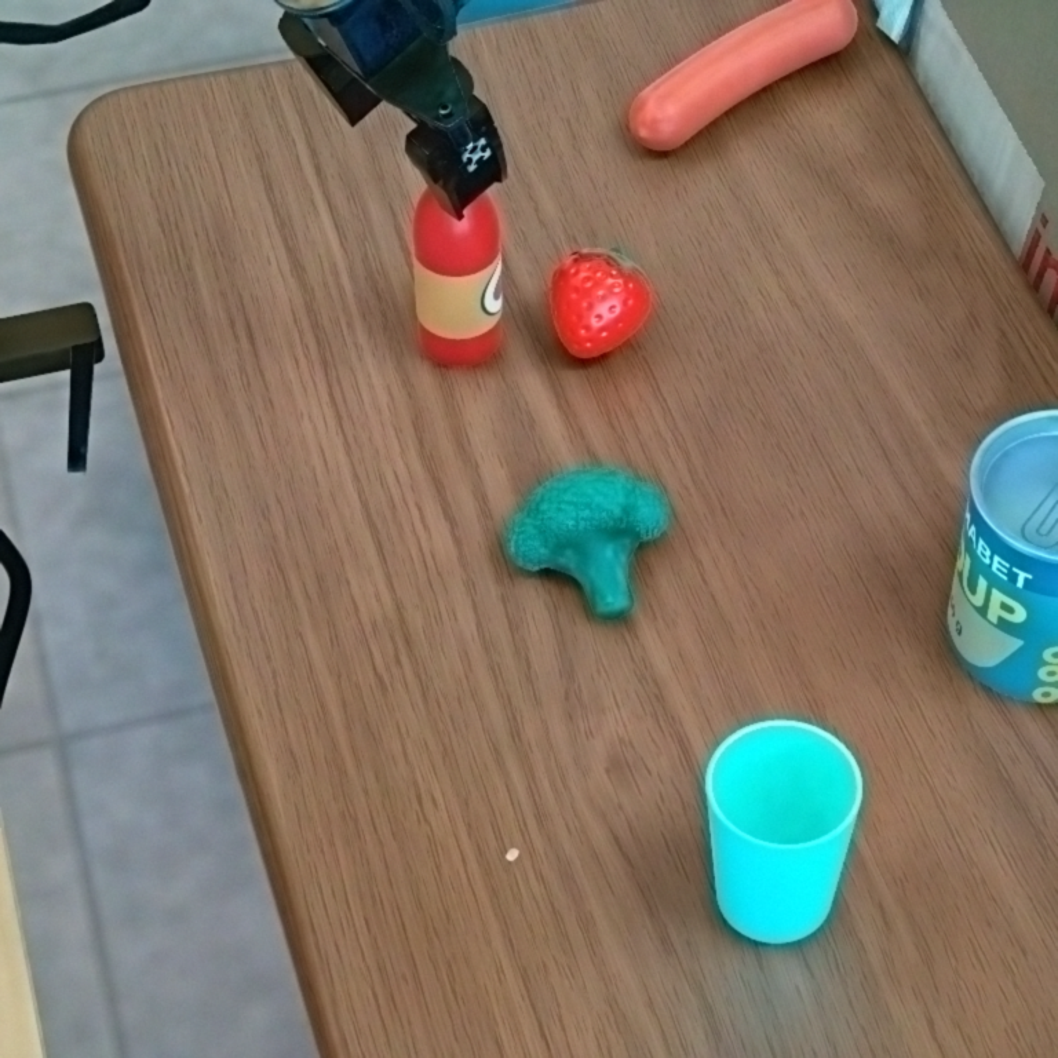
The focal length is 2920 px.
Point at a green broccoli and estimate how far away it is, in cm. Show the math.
Location: (623, 510)
Edges: (566, 572), (630, 475)
Apparent span = sqrt((630 - 566)**2 + (572 - 475)**2) = 116 px
True span ~ 4.2 cm
Depth = focal length * true span / apparent span = 2920 * 4.2 / 116 = 105.7 cm
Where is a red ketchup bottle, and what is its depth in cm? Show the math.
Location: (469, 310)
Edges: (414, 276), (501, 274)
Apparent span = sqrt((501 - 414)**2 + (276 - 274)**2) = 87 px
True span ~ 3.2 cm
Depth = focal length * true span / apparent span = 2920 * 3.2 / 87 = 107.4 cm
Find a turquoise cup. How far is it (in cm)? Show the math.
Location: (785, 853)
Edges: (783, 720), (783, 941)
Apparent span = 941 - 720 = 221 px
True span ~ 7.4 cm
Depth = focal length * true span / apparent span = 2920 * 7.4 / 221 = 97.8 cm
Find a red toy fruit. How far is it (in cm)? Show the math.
Location: (587, 281)
Edges: (559, 335), (632, 262)
Apparent span = sqrt((632 - 559)**2 + (335 - 262)**2) = 103 px
True span ~ 3.8 cm
Depth = focal length * true span / apparent span = 2920 * 3.8 / 103 = 107.7 cm
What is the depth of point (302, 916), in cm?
95.1
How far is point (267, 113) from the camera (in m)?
1.192
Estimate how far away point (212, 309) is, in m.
1.123
